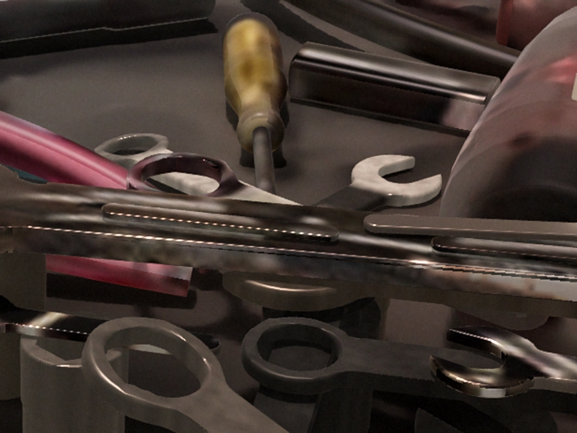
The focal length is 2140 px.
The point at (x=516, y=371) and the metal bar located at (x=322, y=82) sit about twenty-five centimetres from each other.
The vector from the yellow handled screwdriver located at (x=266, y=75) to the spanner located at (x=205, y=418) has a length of twenty-six centimetres.
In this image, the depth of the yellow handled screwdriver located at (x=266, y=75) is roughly seventy-four centimetres.
